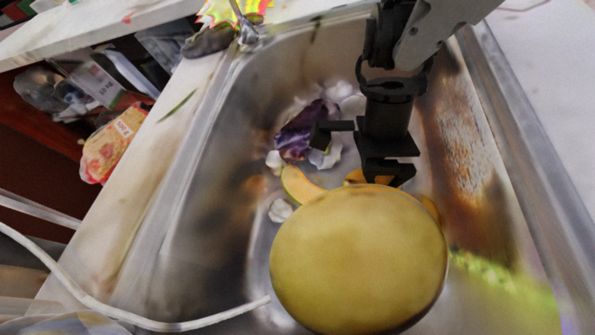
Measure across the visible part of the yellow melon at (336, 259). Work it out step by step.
Real size ≈ 18.6 cm
Edges: (269, 259), (448, 259)
Size in pixels = 448 - 269 = 179 px
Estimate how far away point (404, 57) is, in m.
0.224
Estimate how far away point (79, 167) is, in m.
1.458
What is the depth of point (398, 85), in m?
0.291
